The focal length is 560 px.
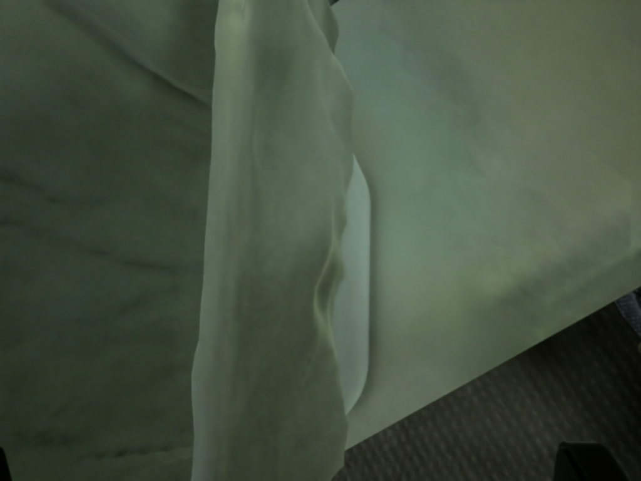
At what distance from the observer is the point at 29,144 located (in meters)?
0.282

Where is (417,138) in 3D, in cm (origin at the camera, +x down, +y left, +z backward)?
(-7.6, -7.1, -41.2)

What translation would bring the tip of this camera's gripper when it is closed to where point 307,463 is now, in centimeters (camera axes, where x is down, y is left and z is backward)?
(3.4, -0.2, -7.0)

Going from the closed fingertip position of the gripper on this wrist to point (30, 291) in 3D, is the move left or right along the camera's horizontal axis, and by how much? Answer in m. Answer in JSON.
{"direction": "left", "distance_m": 0.141}

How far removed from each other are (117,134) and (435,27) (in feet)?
0.804

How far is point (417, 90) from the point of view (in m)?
0.417

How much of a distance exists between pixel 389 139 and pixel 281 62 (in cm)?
27.0

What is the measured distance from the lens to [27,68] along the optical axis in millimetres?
277

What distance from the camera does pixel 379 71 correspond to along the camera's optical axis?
0.428 metres

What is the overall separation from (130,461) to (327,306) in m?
0.164

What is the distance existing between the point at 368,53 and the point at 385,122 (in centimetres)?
5.8

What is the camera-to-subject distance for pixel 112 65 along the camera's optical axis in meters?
0.299

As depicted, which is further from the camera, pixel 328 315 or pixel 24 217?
pixel 24 217

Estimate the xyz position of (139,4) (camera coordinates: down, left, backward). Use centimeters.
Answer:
(-10.3, 7.9, -24.3)

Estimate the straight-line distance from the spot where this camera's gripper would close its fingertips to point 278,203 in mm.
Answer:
74

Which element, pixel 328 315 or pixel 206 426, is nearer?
pixel 206 426

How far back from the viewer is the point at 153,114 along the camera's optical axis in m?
0.342

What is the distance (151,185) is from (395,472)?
847mm

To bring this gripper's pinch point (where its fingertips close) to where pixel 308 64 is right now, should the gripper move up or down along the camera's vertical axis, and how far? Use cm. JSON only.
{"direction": "up", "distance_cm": 9.0}

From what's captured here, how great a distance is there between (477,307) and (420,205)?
0.271ft

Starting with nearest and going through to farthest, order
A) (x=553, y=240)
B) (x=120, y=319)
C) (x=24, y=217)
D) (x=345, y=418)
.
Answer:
(x=345, y=418) → (x=24, y=217) → (x=120, y=319) → (x=553, y=240)

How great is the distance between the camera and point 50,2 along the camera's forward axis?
0.842 feet

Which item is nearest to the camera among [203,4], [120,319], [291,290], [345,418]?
[291,290]

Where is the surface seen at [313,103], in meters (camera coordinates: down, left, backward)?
(-0.045, 0.002, -0.185)

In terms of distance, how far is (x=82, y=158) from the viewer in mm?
310

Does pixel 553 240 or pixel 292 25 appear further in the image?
pixel 553 240

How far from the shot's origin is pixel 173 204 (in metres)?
0.388
